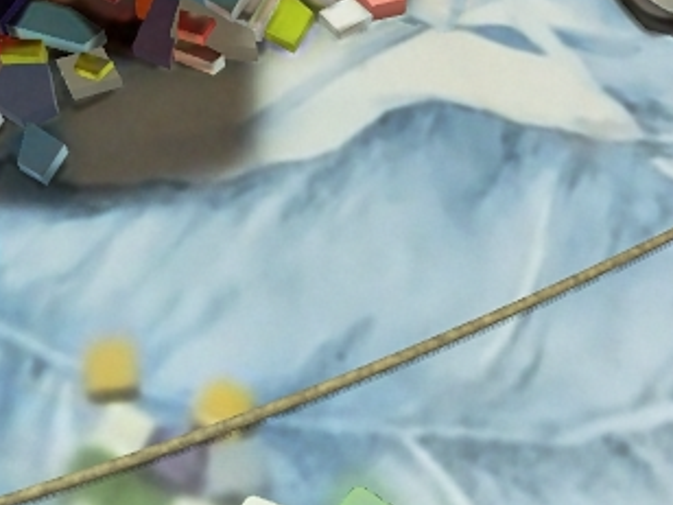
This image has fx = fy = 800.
> Checking: how far is the spot at pixel (44, 25) from my camera right now (inches)?
8.5
> Could you estimate how far the spot at pixel (75, 477) is from the camera (inches)?
6.2
> I want to know how far the spot at pixel (254, 60) is from the camera. [inches]
8.5
> How far into the scene is the spot at pixel (18, 40), counting from the camera (inches)?
8.3
> How far is the spot at pixel (370, 5) from where the picture was taken (inches)?
8.6
> Is the spot at pixel (57, 25) out past 20 in from the camera?
No.
